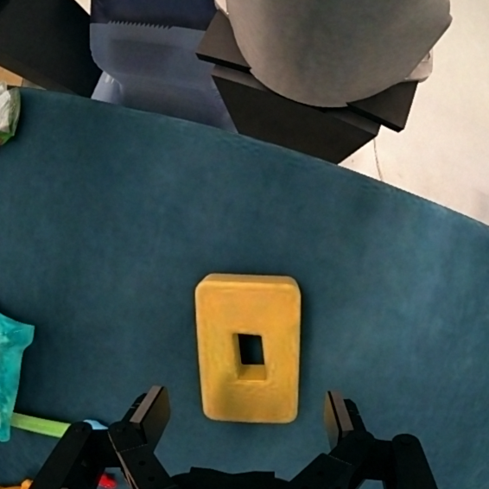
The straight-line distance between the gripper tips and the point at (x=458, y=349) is 20.0 centimeters.
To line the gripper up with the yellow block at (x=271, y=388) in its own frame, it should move 1.4 centimeters to the right and 2.5 centimeters down.
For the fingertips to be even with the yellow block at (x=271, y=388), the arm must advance 5.2 centimeters.
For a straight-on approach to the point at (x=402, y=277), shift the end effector 11.7 centimeters to the right and 5.0 centimeters up.
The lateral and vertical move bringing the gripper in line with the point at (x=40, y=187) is 19.5 centimeters to the left and 12.8 centimeters up.
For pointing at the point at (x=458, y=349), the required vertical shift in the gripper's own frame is down.
